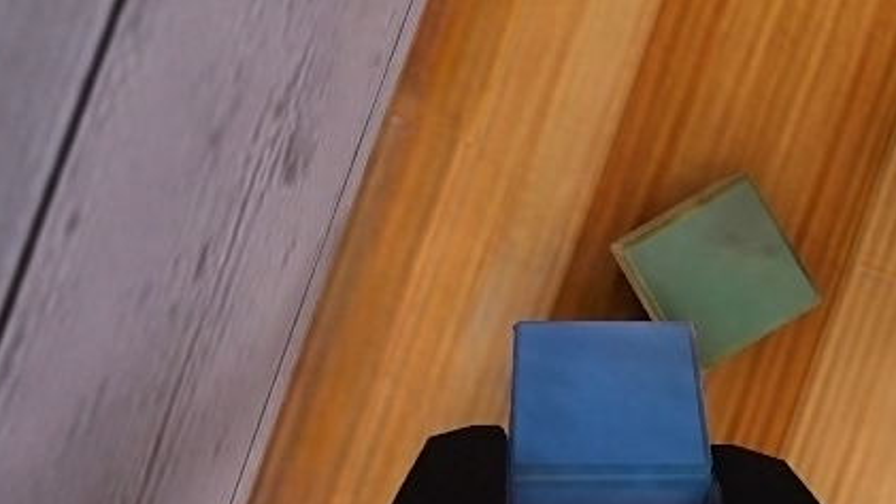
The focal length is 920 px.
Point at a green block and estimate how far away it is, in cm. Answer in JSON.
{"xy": [720, 234], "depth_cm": 17.6}
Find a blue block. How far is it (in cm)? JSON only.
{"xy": [590, 409], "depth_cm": 13.7}
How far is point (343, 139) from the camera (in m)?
0.179
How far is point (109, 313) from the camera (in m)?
0.105
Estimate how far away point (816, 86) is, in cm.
20.6
